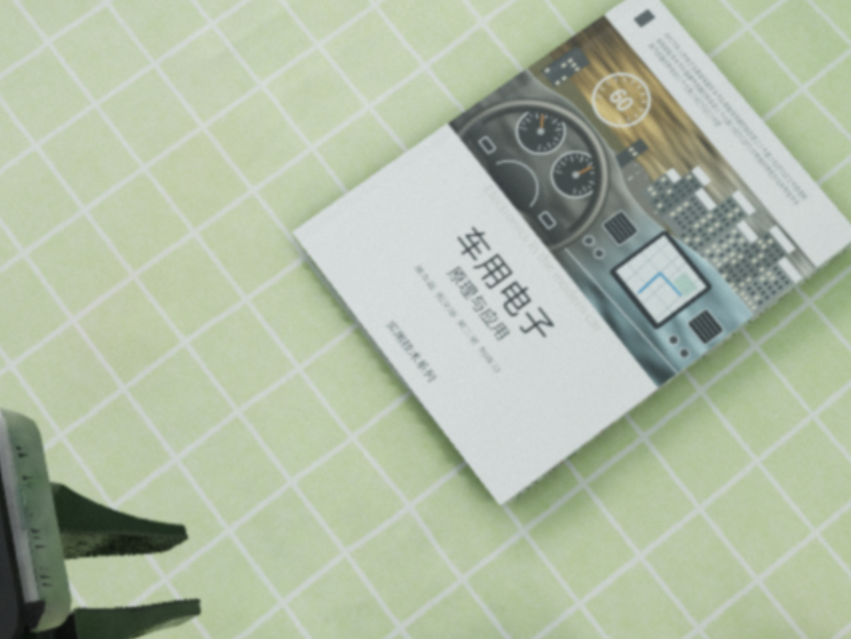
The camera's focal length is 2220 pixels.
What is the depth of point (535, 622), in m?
1.125
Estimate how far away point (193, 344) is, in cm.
117.1
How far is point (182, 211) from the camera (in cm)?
119.6
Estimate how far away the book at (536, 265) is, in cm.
119.8
